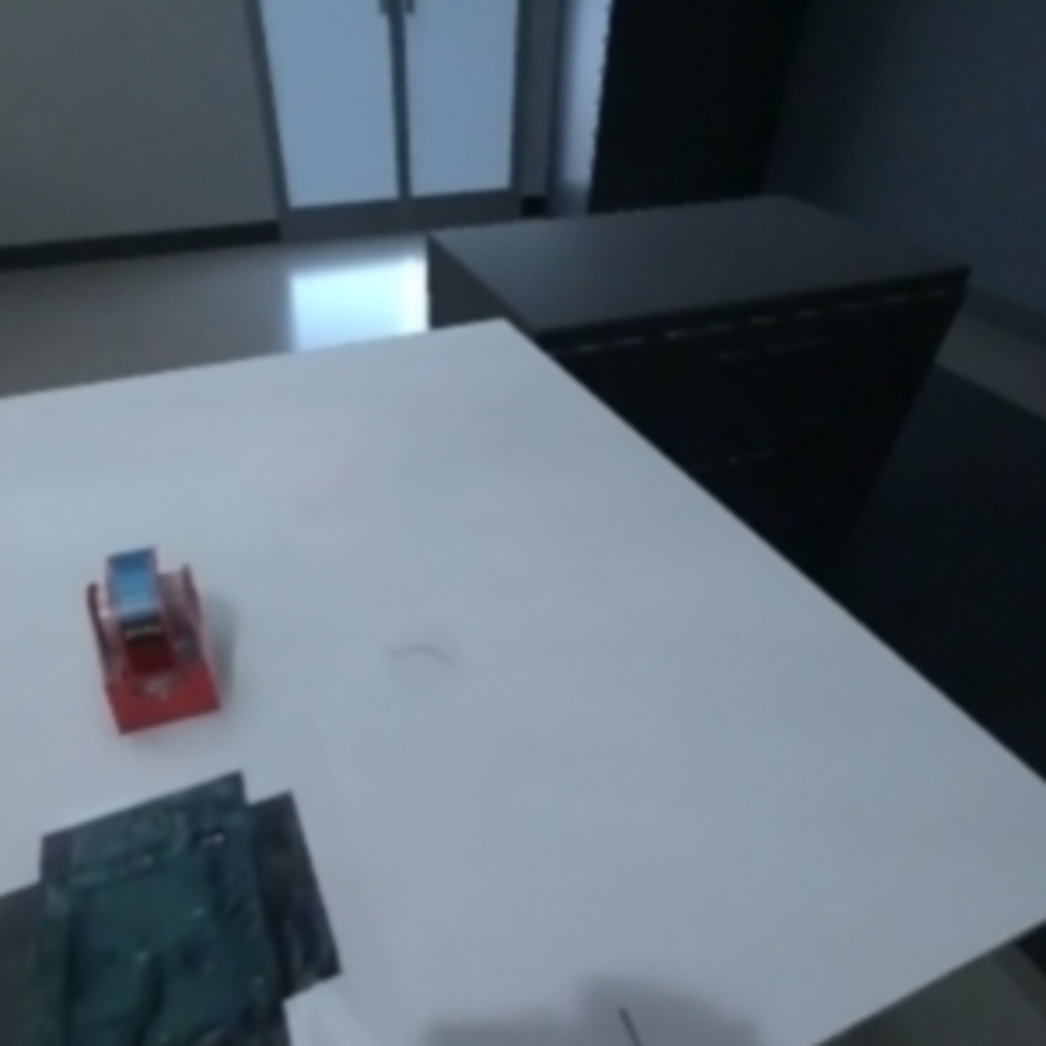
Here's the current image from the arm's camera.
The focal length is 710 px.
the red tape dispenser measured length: 10 cm
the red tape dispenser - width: 6 cm
